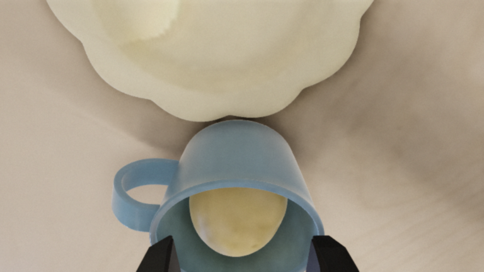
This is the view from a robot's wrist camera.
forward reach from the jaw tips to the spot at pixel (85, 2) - 38 mm.
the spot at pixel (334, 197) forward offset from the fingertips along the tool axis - 43 mm.
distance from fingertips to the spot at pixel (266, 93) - 55 mm.
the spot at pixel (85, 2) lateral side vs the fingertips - Left.
